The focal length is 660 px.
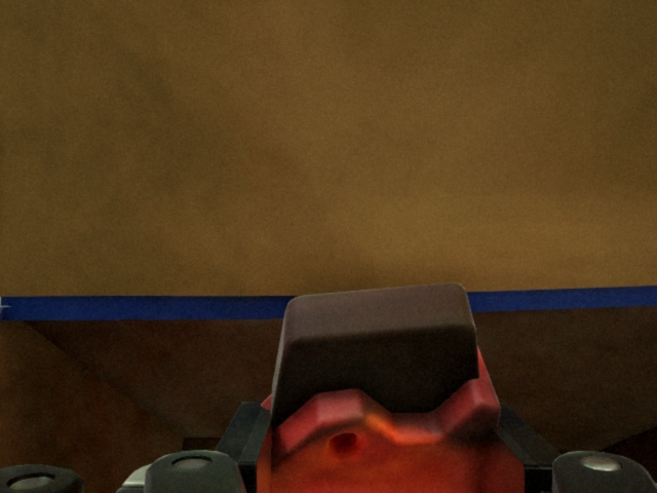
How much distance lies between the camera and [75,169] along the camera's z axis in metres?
0.15

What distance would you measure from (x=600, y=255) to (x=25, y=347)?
144mm

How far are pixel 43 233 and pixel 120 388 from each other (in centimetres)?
10.7

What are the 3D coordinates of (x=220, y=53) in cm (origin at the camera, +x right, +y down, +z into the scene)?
(-2.4, -4.2, 14.6)

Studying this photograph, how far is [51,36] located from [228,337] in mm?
98

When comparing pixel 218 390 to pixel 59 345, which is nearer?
pixel 59 345

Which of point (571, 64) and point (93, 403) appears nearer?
point (571, 64)

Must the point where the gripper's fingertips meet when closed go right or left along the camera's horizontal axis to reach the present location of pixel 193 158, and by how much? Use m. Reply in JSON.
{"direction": "left", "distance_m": 0.039}

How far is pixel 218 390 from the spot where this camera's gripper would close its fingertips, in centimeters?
14.6

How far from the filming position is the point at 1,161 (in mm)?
148

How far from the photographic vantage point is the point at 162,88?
14.5 cm

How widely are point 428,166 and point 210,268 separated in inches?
2.19

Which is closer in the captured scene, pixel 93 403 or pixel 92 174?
pixel 92 174

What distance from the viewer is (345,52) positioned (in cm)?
15.0

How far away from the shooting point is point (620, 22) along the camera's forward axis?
5.80 inches

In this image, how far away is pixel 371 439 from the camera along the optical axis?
4.33 inches

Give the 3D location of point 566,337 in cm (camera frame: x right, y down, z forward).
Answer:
(7.5, 2.9, 21.0)

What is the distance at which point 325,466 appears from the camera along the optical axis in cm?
11.3

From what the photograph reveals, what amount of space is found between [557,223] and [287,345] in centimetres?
8.2

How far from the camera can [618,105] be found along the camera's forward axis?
15.2cm

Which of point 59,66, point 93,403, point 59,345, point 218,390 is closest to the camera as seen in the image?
point 59,66

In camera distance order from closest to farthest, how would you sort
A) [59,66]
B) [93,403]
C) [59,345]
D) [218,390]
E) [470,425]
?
[470,425] < [59,66] < [59,345] < [93,403] < [218,390]

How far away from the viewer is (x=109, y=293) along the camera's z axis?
0.503 ft

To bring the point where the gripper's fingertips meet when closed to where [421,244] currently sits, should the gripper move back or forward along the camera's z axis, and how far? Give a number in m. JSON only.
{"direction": "forward", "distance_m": 0.023}

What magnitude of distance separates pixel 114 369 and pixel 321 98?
122 millimetres

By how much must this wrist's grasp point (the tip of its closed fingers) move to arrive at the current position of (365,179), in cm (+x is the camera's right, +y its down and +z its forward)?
(0.0, -5.6, 2.2)

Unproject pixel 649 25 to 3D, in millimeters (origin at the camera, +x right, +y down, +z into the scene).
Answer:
(71, -49, 147)
